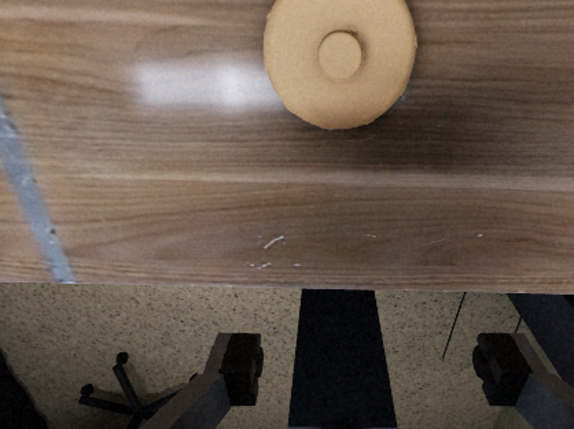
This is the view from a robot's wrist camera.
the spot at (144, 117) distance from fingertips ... 214 mm
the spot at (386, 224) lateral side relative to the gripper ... right
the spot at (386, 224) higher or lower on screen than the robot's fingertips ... higher
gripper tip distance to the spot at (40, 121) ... 269 mm
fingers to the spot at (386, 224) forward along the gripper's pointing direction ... 151 mm
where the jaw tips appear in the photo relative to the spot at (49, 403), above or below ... above
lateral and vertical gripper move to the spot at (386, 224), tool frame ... right by 33 mm and down by 44 mm
